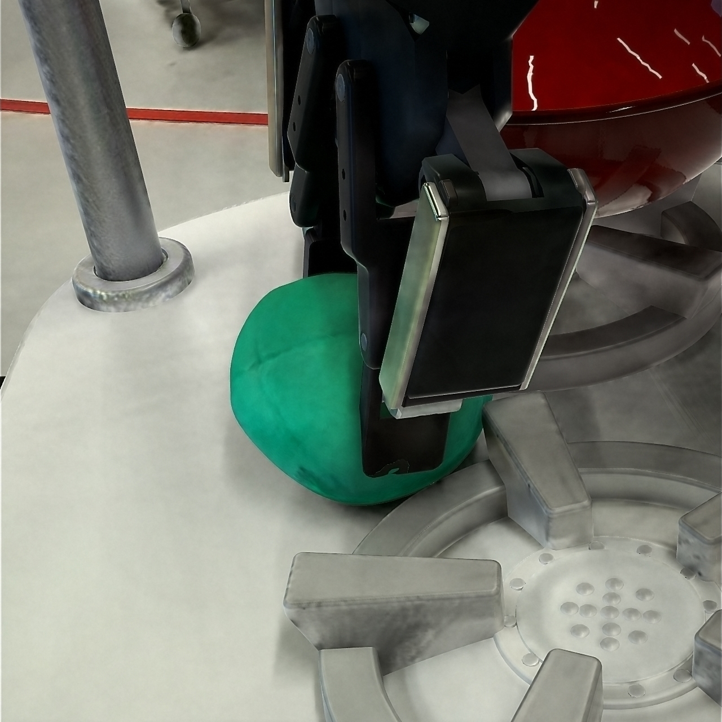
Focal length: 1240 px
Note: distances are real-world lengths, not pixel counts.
line length the spot at pixel (586, 611) to the spot at pixel (13, 500) ... 17 cm
the spot at pixel (502, 245) range from camera ... 23 cm
the spot at pixel (13, 500) range from camera ... 36 cm
estimated depth of the spot at pixel (392, 526) ... 31 cm
the spot at pixel (712, 677) depth estimate ... 25 cm
lens-to-spot at pixel (625, 526) distance ... 30 cm
d(the spot at pixel (712, 677), the spot at pixel (709, 333)) ... 16 cm
